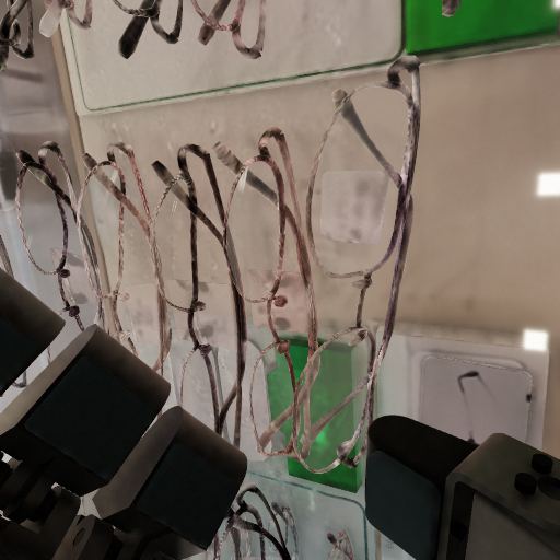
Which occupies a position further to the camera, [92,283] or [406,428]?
[92,283]

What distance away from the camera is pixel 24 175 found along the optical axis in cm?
18.1

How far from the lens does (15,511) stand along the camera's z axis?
0.306 ft

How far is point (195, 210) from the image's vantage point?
0.16m

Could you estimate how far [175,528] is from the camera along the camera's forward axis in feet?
0.34

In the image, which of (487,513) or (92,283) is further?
(92,283)

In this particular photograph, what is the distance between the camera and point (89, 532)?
10.1 cm

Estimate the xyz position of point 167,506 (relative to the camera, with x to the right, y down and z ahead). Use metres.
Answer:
(-0.026, 0.052, 0.101)

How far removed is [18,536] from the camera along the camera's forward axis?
91mm

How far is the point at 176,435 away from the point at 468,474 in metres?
0.07

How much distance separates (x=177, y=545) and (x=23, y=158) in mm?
175

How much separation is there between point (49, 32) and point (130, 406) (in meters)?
0.14

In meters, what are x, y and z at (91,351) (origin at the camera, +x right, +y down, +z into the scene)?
(-0.042, 0.016, 0.099)

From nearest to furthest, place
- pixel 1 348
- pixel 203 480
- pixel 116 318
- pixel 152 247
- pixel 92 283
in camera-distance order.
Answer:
pixel 1 348 < pixel 203 480 < pixel 152 247 < pixel 92 283 < pixel 116 318

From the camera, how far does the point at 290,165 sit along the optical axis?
152mm

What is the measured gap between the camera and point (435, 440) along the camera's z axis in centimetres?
10.9
